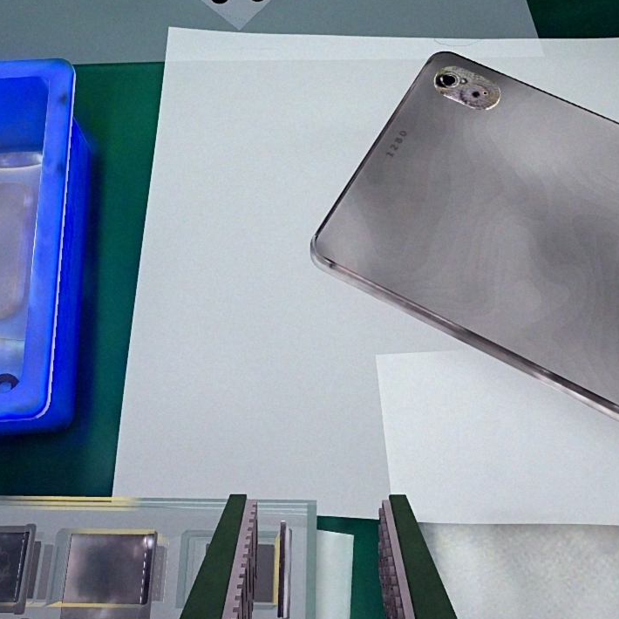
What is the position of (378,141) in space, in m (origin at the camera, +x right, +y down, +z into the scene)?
(0.031, -0.074, 0.318)

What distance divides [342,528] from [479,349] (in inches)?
3.47

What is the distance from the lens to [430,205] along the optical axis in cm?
30.5

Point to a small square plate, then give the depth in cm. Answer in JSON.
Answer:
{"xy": [284, 577], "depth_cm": 20.5}

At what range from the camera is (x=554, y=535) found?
26.5 cm

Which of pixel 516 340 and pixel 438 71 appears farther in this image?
pixel 438 71

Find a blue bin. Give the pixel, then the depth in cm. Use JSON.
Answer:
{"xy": [15, 112], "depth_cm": 31.2}

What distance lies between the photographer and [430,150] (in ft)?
1.04

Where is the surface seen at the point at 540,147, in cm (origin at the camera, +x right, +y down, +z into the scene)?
(10.2, -7.2, 31.6)

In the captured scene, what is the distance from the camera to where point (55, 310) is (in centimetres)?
25.3

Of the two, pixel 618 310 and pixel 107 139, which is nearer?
pixel 618 310

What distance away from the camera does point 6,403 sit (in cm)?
23.7

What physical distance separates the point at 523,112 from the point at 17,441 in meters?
0.26

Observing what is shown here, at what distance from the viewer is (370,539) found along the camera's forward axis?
0.877 feet

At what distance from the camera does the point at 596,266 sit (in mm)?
293

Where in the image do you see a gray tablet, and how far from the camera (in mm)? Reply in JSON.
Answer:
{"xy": [506, 237], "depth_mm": 298}

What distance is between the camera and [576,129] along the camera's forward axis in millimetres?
320

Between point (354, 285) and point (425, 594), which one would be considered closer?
point (425, 594)

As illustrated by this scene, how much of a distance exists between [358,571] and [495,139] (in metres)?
0.19

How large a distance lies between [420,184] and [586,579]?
0.17m
